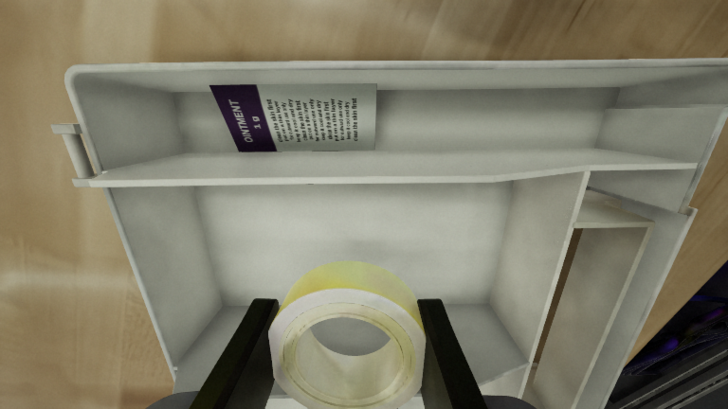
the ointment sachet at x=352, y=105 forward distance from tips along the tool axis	0.043 m.
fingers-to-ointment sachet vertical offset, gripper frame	Up: 0.064 m.
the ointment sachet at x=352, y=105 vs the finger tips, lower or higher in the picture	Higher.
